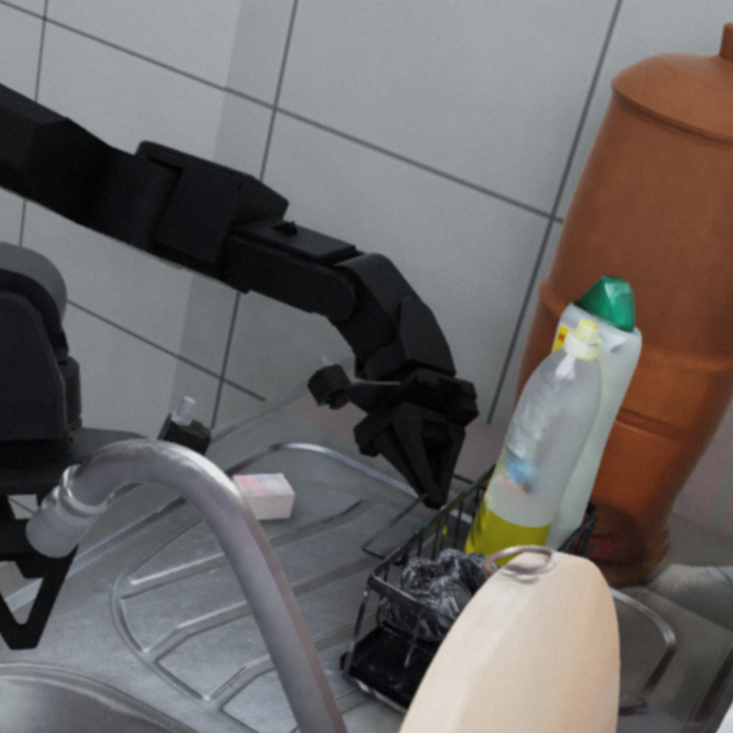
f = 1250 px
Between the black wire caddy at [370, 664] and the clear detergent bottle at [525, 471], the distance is 18.6 cm.
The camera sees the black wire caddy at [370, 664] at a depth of 94.0 cm.
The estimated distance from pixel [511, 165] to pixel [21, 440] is 69.9 cm.
